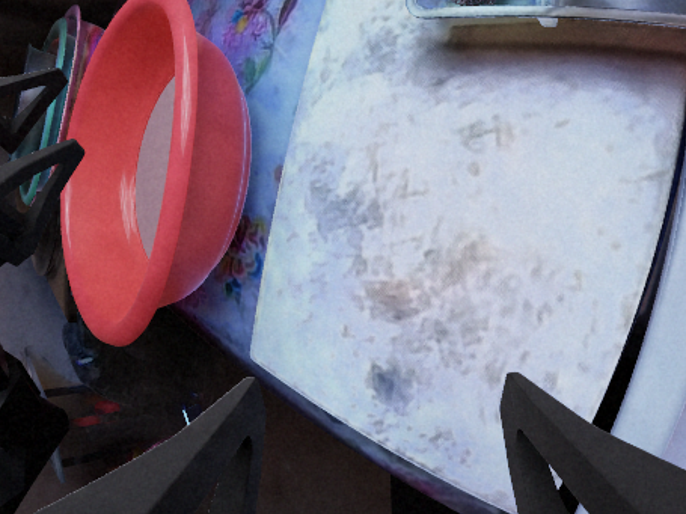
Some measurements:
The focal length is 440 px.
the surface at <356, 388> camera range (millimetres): 324
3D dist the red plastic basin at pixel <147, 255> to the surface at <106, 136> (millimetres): 176
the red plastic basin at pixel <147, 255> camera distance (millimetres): 536
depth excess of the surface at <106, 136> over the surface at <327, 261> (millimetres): 194
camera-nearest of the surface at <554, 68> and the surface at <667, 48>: surface at <667, 48>
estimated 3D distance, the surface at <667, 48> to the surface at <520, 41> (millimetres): 92
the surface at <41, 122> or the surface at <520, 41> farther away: surface at <41, 122>
